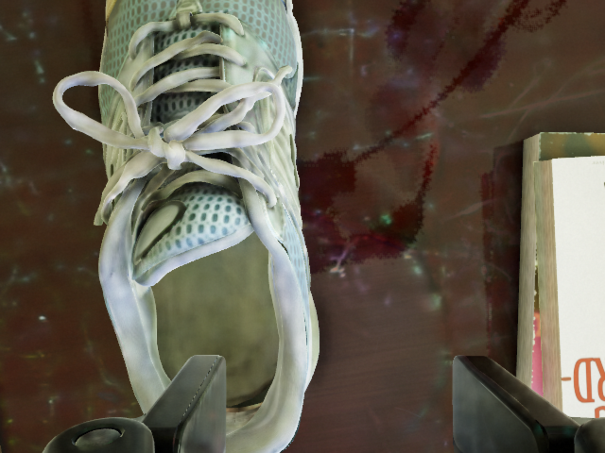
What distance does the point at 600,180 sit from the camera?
22.5 centimetres

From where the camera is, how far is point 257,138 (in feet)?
0.527

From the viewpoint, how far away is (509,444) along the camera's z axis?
71 mm

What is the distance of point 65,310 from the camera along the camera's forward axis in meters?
0.274

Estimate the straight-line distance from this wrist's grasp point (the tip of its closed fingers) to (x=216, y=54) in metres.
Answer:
0.144

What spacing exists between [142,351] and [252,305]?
6.0 cm

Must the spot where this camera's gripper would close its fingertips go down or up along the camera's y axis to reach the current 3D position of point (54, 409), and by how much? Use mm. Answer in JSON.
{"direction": "down", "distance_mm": 65}

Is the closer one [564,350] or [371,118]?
[564,350]

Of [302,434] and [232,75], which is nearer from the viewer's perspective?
[232,75]

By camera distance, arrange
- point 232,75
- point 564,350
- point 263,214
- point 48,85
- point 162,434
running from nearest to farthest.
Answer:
point 162,434, point 263,214, point 232,75, point 564,350, point 48,85

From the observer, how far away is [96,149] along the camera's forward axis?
27.1 cm

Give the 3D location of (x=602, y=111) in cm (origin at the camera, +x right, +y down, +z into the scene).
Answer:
(16.8, -6.4, 27.0)

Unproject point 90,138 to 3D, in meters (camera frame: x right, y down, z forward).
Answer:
(-0.119, -0.050, 0.270)

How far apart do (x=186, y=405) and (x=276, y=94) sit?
0.376ft

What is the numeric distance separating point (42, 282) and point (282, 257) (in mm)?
176

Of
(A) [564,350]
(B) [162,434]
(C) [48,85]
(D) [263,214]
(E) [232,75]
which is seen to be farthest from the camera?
(C) [48,85]

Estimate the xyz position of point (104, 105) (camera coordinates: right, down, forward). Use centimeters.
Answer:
(-9.3, -5.7, 22.6)

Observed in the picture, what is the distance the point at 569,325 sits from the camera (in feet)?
0.744

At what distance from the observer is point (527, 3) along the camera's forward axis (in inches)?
10.54

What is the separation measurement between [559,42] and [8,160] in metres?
0.315

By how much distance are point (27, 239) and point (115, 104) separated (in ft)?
0.377

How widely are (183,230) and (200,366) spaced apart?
71 millimetres

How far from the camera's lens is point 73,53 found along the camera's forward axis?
26.9 cm

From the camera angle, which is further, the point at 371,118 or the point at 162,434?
the point at 371,118

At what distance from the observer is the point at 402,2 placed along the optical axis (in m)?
0.268

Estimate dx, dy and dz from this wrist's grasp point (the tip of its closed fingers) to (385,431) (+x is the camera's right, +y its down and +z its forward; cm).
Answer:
(3.9, 7.9, 17.3)

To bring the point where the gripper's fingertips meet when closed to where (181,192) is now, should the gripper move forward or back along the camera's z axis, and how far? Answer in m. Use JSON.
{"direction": "forward", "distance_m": 0.066}
